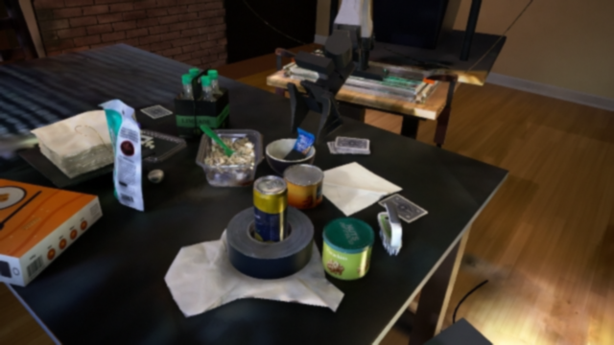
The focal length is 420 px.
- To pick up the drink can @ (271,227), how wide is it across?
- 5.5 centimetres, roughly.
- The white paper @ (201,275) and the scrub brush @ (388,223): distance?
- About 35.3 centimetres apart.
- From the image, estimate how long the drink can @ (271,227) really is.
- Roughly 11.5 centimetres at its longest.
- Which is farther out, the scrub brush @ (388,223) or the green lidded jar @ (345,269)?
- That's the scrub brush.
